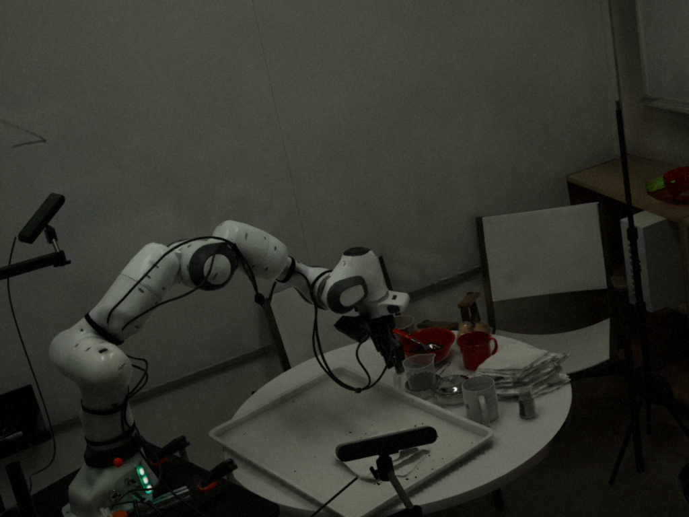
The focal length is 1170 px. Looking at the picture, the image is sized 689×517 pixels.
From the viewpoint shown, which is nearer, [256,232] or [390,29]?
[256,232]

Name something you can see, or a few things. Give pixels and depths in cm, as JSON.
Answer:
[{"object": "folded towels", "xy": [509, 356], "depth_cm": 303.7}, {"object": "red mug", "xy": [472, 343], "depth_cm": 319.6}, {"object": "white chair", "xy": [556, 264], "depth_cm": 408.9}, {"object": "piled cloth", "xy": [544, 358], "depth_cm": 297.6}, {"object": "grey mug", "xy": [482, 409], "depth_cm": 281.6}]

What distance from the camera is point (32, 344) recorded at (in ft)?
11.81

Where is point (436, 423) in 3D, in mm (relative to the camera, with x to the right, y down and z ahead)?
(228, 411, 2914)

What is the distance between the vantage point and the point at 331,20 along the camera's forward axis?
374.4 cm

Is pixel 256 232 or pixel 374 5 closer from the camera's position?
pixel 256 232

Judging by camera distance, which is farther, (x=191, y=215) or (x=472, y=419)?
(x=191, y=215)

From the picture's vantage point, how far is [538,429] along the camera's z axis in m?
2.80

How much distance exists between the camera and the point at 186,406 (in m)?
3.88

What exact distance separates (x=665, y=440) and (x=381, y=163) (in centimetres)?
133.8

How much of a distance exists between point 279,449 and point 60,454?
1096mm

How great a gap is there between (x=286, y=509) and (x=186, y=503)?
0.860 ft

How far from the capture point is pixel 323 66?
3.77 m

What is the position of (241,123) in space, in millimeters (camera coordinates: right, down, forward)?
(-326, -426, 3704)

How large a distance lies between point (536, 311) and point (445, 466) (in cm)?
178.0

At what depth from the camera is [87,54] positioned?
344.9 centimetres

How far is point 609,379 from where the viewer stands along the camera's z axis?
4419 mm

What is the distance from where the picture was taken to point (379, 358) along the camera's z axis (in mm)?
3325
